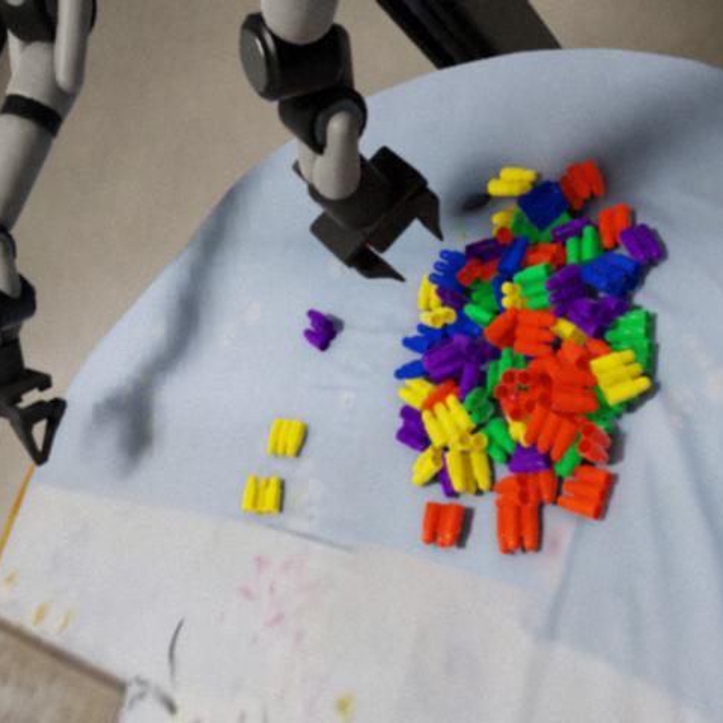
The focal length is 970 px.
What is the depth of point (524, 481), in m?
0.858
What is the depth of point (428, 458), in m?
0.912
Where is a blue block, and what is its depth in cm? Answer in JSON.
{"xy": [597, 270], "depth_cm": 87.5}
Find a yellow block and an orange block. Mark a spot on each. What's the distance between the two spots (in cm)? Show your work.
Yellow block: at (445, 425), depth ≈ 91.3 cm
Orange block: at (517, 410), depth ≈ 86.9 cm
Offset across the image ≈ 6.4 cm
Depth offset = 91.3 - 86.9 = 4.4 cm
Total distance = √(offset across the image² + depth offset²) = √(6.4² + 4.4²) = 7.8 cm
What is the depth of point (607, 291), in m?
0.876
